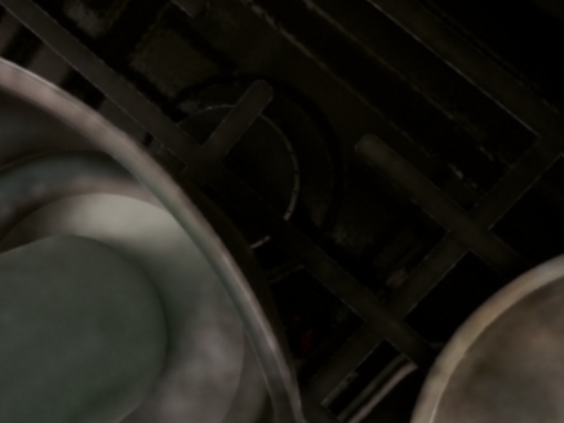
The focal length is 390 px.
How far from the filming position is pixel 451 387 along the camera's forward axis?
0.539 feet

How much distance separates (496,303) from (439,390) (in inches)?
1.61

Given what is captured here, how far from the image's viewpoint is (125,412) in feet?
0.501

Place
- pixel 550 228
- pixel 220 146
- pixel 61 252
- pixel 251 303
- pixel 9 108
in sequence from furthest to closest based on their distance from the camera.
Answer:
pixel 550 228, pixel 220 146, pixel 61 252, pixel 9 108, pixel 251 303

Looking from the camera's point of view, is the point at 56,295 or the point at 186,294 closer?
the point at 56,295

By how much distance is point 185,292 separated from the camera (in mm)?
168

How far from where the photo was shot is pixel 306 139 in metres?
0.223

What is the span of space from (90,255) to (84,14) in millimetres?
146

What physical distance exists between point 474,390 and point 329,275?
0.074 m

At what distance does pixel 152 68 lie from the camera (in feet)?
0.767

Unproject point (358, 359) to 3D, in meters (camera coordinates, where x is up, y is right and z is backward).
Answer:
(-0.063, 0.032, -0.168)

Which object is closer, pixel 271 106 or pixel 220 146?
pixel 220 146

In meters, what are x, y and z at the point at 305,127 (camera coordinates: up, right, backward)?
(0.048, 0.013, -0.222)

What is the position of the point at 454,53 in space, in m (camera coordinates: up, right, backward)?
(0.063, 0.069, -0.161)

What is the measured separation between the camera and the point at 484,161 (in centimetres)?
20.6

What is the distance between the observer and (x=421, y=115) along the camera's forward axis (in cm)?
21.0

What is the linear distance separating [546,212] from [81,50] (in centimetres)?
23.7

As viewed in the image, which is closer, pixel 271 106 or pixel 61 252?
pixel 61 252

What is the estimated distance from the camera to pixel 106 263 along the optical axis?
0.509 feet

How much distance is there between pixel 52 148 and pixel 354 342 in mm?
148

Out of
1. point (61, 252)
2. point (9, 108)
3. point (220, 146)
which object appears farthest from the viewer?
point (220, 146)

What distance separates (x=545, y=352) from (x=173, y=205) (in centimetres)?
16.0

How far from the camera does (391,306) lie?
16.6cm
